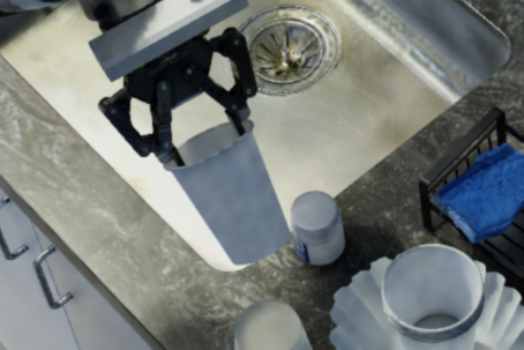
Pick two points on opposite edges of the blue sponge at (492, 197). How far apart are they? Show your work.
True size ≈ 6.9 cm
Endpoints: (467, 168), (513, 221)
Size in the image = sqrt((513 - 467)^2 + (221 - 168)^2) = 70 px
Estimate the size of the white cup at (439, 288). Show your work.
True size ≈ 8.9 cm
Endpoints: (380, 288), (483, 288)
Size in the image = 483 - 380 = 103 px
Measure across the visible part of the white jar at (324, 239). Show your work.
True size ≈ 4.7 cm
Endpoints: (294, 245), (343, 237)
Size in the image = sqrt((343 - 294)^2 + (245 - 237)^2) = 50 px
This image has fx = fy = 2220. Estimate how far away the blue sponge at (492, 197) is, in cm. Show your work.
Distance = focal length * true size / size in the image = 2220 * 6.9 / 70 = 218.8 cm
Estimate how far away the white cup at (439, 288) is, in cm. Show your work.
Distance = focal length * true size / size in the image = 2220 * 8.9 / 103 = 191.8 cm
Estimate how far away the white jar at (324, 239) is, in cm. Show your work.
Distance = focal length * true size / size in the image = 2220 * 4.7 / 50 = 208.7 cm
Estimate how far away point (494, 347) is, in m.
2.037
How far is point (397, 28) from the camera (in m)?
2.427
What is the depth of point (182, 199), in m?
2.358
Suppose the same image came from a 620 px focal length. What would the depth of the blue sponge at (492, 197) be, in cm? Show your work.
Distance = focal length * true size / size in the image = 620 * 6.9 / 70 = 61.1 cm
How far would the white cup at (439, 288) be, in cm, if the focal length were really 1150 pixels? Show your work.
Distance = focal length * true size / size in the image = 1150 * 8.9 / 103 = 99.4 cm
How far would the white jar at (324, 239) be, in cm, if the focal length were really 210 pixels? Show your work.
Distance = focal length * true size / size in the image = 210 * 4.7 / 50 = 19.7 cm
